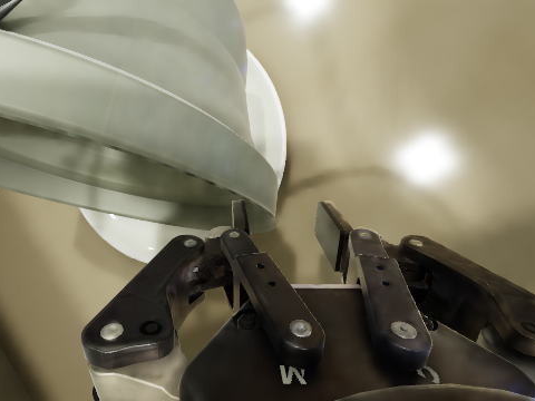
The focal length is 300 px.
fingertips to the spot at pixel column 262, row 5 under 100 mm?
No
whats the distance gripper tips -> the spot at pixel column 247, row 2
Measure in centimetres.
18.4
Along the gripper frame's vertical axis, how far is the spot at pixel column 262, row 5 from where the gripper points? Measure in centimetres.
12.5 up
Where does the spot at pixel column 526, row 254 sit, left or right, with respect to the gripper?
right
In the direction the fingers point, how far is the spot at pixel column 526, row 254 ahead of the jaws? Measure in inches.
0.8
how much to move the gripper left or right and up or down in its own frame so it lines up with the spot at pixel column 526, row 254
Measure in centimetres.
18.1 to the right, 4.3 down
